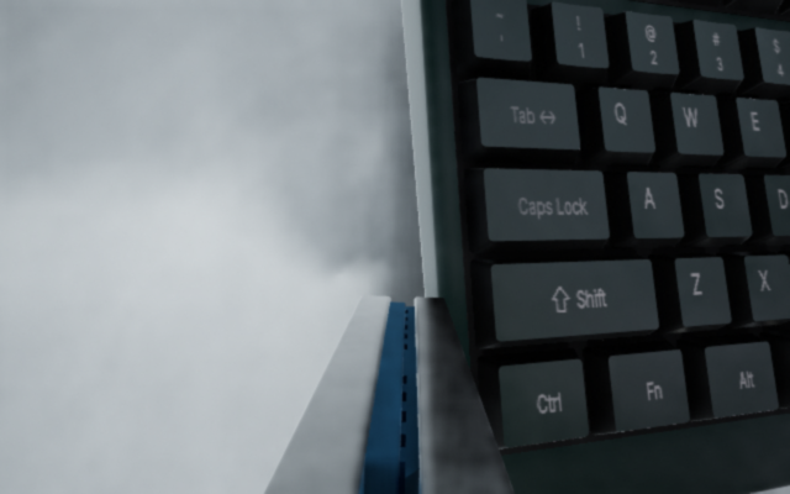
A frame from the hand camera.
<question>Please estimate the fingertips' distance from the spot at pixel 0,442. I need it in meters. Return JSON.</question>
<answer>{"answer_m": 0.101}</answer>
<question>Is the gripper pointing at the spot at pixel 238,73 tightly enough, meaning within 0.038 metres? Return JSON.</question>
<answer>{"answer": false}</answer>
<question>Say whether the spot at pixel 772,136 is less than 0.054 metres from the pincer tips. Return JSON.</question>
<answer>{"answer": false}</answer>
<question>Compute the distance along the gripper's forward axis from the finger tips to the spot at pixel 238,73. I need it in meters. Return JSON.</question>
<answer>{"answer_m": 0.052}</answer>
